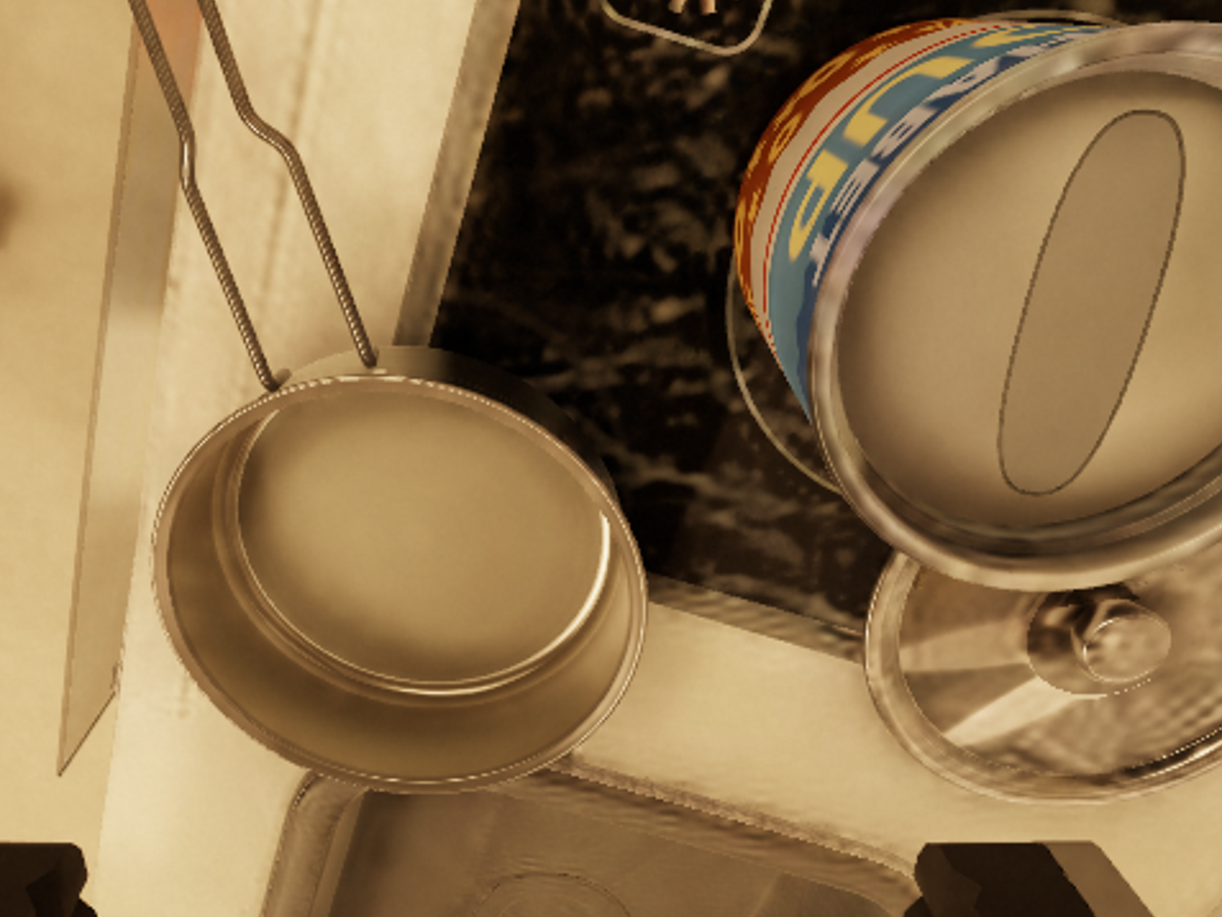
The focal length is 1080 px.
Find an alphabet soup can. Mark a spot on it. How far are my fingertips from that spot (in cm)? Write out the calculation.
Where the fingertips would meet: at (500, 887), depth ≈ 10.5 cm
Alphabet soup can: at (1161, 239), depth ≈ 12.9 cm
Ahead = object depth - fingertip depth = 12.9 - 10.5 = 2.4 cm
Right of the fingertips ≈ 7.9 cm
Down from the fingertips ≈ -7.1 cm
Total distance = √(ahead² + right² + down²) = √(2.4² + 7.9² + (-7.1)²) = 10.9 cm
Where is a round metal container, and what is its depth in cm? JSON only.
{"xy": [336, 610], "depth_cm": 24.4}
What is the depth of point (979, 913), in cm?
9.0
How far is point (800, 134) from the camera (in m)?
0.165
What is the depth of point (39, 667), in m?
1.106
